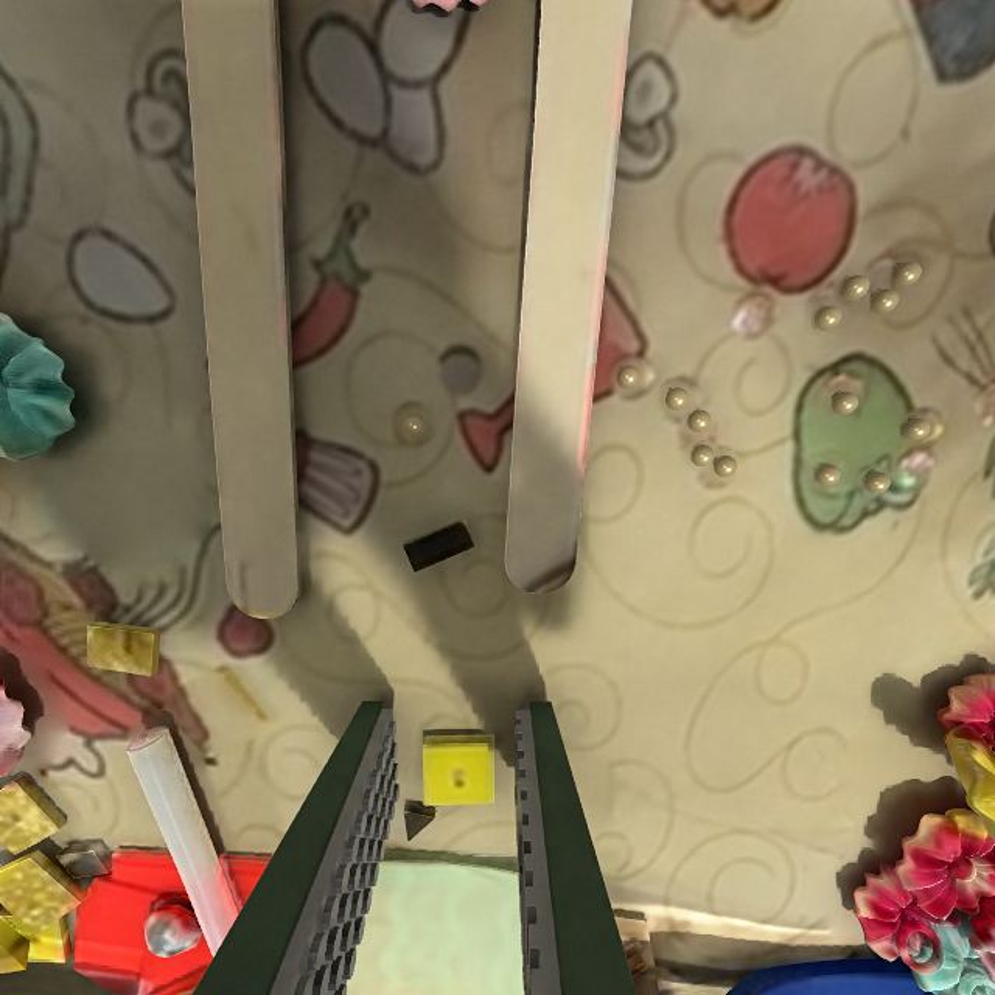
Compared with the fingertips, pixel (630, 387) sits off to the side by 3.4 cm to the right.
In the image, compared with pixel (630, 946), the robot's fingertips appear higher.
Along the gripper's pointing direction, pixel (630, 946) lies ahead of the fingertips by 0.5 cm.
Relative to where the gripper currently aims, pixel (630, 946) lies 4.2 cm to the right and 5.9 cm down.
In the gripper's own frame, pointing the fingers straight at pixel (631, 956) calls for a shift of 4.3 cm to the right and 6.2 cm down.
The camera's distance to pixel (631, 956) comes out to 10.6 cm.
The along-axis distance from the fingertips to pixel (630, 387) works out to 0.6 cm.
